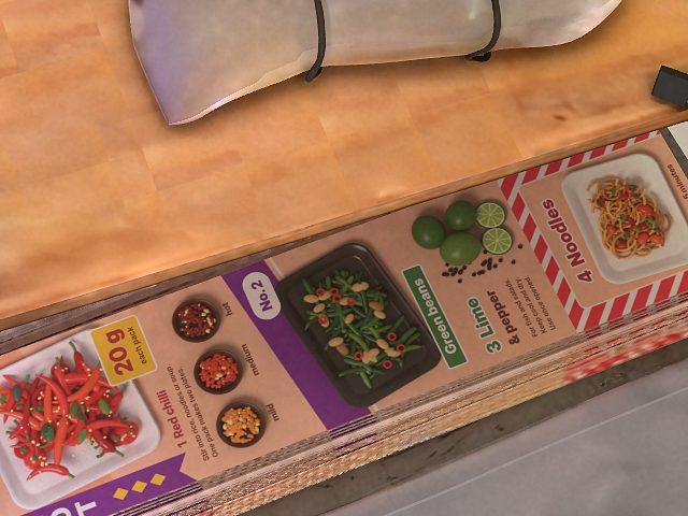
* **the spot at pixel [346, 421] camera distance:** 110 cm
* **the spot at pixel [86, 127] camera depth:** 91 cm
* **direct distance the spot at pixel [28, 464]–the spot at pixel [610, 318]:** 38 cm
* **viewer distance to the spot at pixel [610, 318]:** 114 cm
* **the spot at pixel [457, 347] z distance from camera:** 112 cm
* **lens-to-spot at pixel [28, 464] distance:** 108 cm
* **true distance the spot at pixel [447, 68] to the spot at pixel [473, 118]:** 3 cm
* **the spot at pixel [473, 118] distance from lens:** 92 cm
